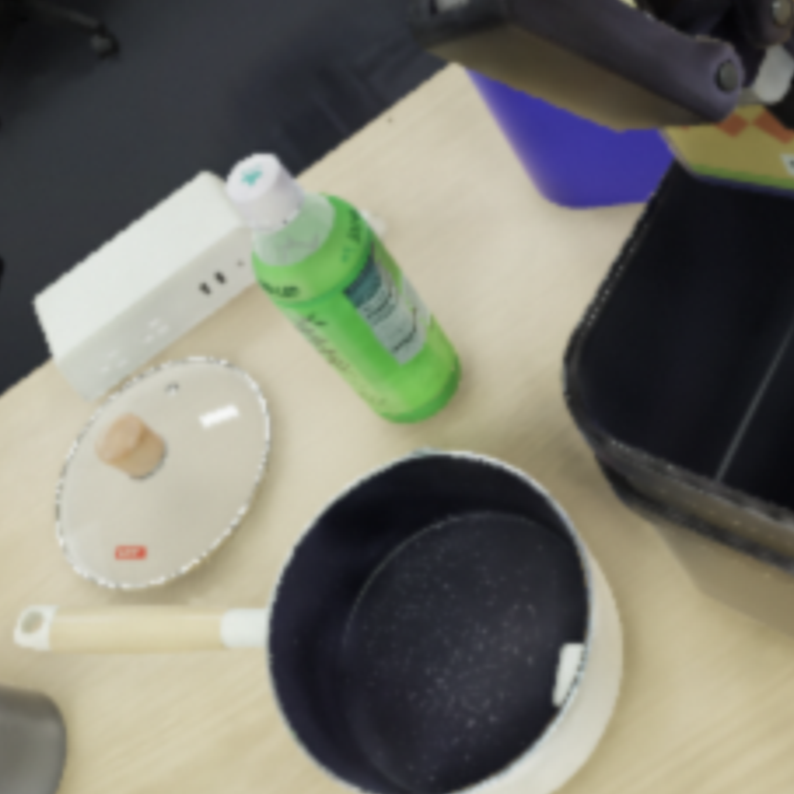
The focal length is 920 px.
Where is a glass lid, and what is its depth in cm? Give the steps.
Pixel: (141, 519)
Edge pixels: (74, 566), (255, 384)
Apparent span = √((255 - 74)² + (566 - 384)²) = 257 px
Actual span ≈ 16.8 cm
Depth = focal length × actual span / apparent span = 920 × 16.8 / 257 = 60.1 cm
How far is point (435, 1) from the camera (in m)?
0.151
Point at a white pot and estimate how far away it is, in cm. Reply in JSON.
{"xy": [438, 550], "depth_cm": 52.6}
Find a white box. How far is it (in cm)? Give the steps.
Pixel: (120, 316)
Edge pixels: (113, 238), (183, 331)
Apparent span = √((183 - 113)² + (331 - 238)²) = 116 px
Actual span ≈ 8.9 cm
Depth = focal length × actual span / apparent span = 920 × 8.9 / 116 = 70.6 cm
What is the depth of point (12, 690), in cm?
55.1
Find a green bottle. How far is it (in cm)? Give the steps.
Pixel: (421, 365)
Edge pixels: (311, 344), (401, 272)
Apparent span = √((401 - 311)² + (344 - 272)²) = 115 px
Actual span ≈ 6.4 cm
Depth = focal length × actual span / apparent span = 920 × 6.4 / 115 = 51.2 cm
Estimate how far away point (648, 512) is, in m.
0.325
